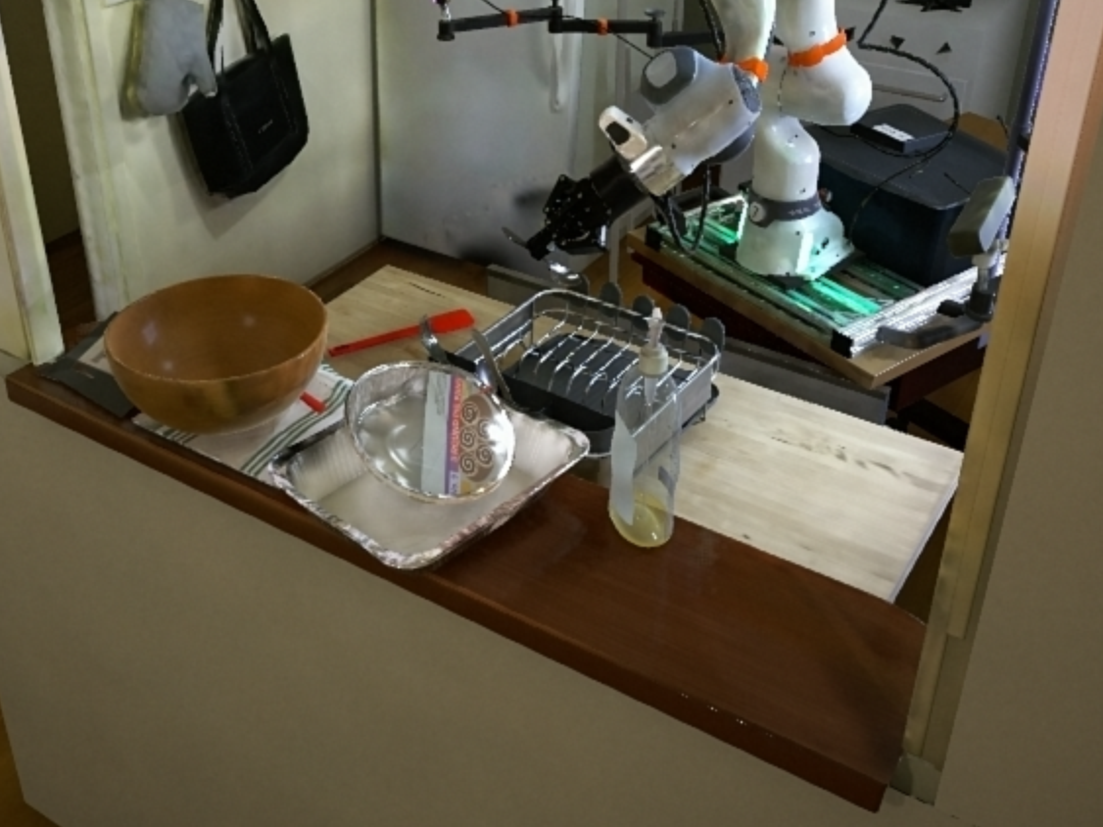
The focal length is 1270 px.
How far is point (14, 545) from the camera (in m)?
2.003
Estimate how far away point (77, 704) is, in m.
2.109
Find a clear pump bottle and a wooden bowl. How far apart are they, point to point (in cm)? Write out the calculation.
Clear pump bottle: pixel (639, 492), depth ~ 139.9 cm
Wooden bowl: pixel (206, 351), depth ~ 172.0 cm
Offset across the image ~ 56.2 cm
Depth offset = 172.0 - 139.9 = 32.1 cm
Straight-line distance = sqrt(offset across the image**2 + depth offset**2) = sqrt(56.2**2 + 32.1**2) = 64.7 cm
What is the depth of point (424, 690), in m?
1.548
